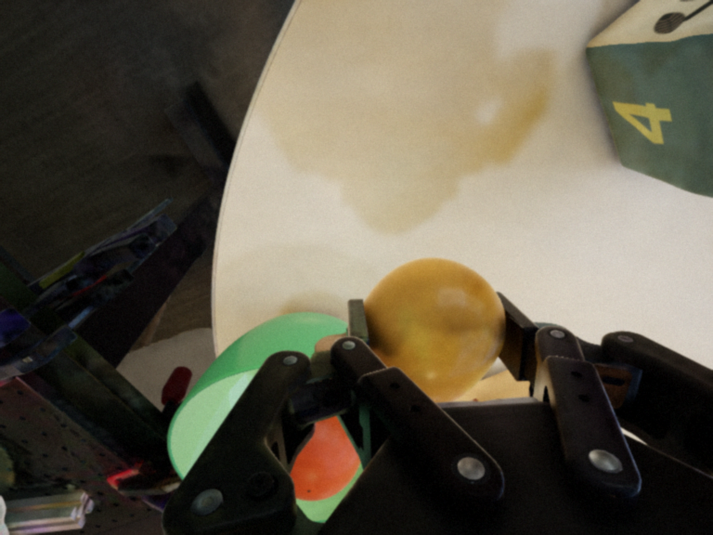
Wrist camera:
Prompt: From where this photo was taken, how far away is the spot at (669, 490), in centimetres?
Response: 7.0 centimetres

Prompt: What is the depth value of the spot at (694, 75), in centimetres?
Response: 14.1 centimetres

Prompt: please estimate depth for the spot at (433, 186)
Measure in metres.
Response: 0.232 metres

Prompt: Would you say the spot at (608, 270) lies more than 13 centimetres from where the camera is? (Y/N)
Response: Y

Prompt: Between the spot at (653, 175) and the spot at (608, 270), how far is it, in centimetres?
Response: 9.0 centimetres

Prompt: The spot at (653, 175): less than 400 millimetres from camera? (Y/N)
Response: Y

